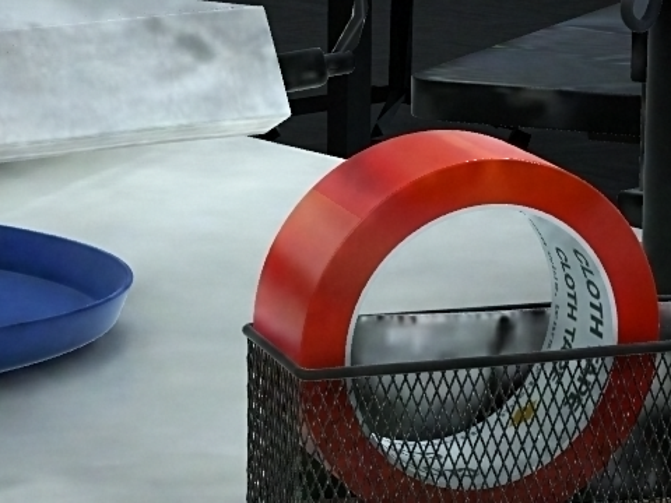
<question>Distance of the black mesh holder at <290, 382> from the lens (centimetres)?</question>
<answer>I'd say 89 cm.</answer>
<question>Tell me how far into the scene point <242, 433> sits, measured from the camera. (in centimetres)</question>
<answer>106 cm.</answer>
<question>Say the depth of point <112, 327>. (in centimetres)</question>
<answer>About 120 cm from the camera.</answer>
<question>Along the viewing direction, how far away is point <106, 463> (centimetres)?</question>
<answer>102 cm, roughly.</answer>
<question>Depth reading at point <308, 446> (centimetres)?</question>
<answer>The depth is 91 cm.</answer>
